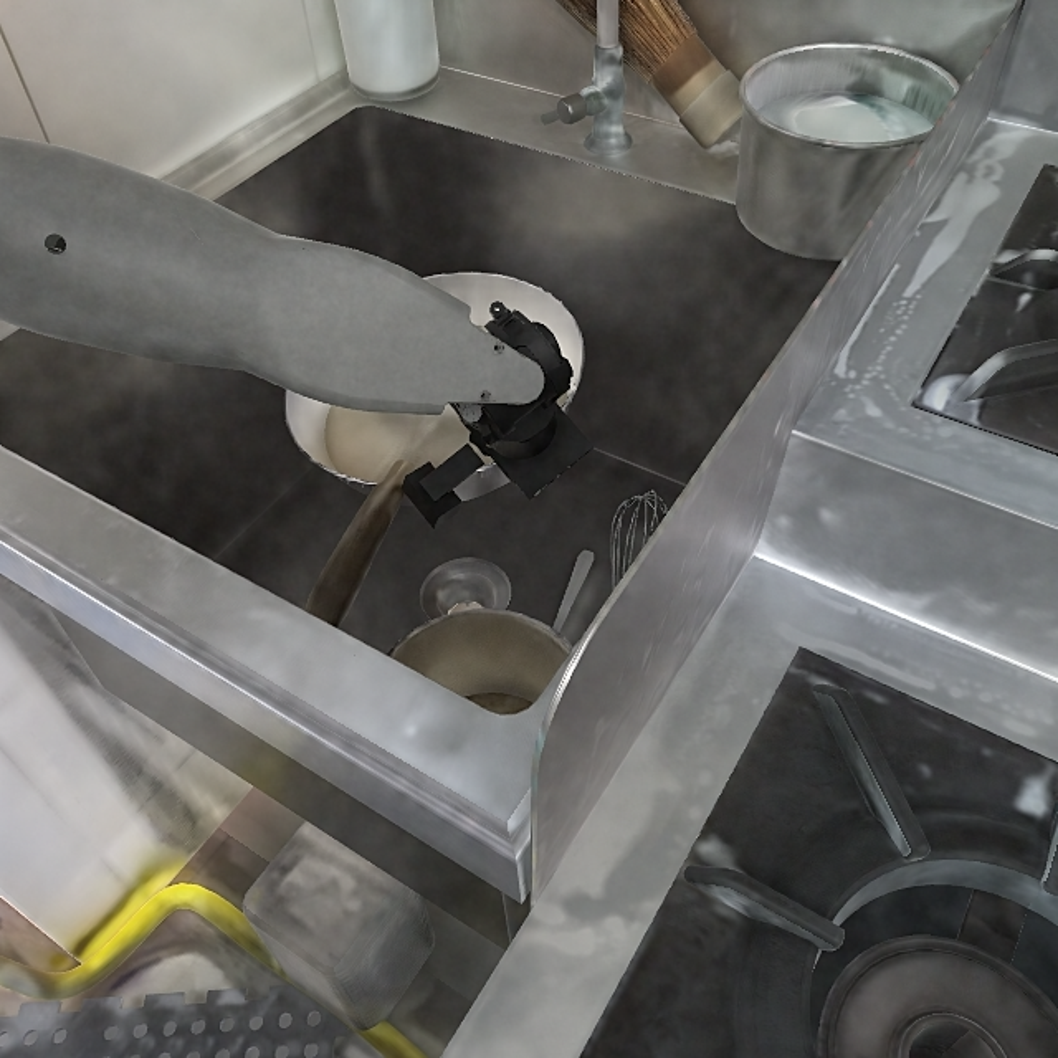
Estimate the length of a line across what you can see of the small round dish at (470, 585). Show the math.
True size: about 9.3 cm
Opposite edges: (419, 592), (508, 580)
Size in the image = sqrt((508 - 419)^2 + (592 - 580)^2) = 90 px
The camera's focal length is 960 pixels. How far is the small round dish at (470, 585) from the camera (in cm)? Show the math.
Distance = focal length * true size / size in the image = 960 * 9.3 / 90 = 99.2 cm
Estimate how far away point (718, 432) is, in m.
0.991
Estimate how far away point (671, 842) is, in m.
0.481
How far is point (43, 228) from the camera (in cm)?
50.6
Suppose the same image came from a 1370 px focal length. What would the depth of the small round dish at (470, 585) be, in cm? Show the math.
Distance = focal length * true size / size in the image = 1370 * 9.3 / 90 = 141.6 cm
